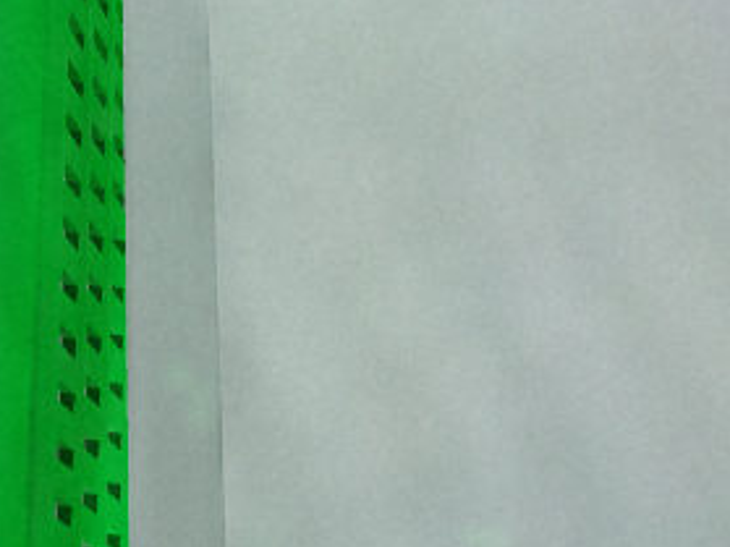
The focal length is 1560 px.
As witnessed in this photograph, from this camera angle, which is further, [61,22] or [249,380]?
[61,22]

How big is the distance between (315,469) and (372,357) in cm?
1.5

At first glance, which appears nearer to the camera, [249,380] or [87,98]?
[249,380]

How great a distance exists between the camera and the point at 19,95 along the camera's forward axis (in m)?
0.19

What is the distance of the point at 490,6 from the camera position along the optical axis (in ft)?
0.63

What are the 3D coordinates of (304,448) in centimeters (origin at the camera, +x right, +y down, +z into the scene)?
(-0.7, 1.9, 17.1)

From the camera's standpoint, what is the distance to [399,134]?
0.608 ft

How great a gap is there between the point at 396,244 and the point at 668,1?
0.156 feet

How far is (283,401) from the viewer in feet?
0.56

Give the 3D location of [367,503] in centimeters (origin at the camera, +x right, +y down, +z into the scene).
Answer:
(0.0, 2.5, 17.0)

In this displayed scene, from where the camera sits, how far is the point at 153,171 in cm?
9.2

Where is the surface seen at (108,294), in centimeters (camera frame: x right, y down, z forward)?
(-3.6, 0.3, 21.7)

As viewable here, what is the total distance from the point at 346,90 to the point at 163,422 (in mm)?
104

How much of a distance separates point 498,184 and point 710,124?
0.090 ft

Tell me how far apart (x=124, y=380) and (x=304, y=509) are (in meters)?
0.06

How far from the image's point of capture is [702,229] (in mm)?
187

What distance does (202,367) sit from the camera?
3.47 inches

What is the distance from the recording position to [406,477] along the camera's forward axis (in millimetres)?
172

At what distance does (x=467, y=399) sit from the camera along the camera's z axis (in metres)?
0.18

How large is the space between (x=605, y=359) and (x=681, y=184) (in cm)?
2.4
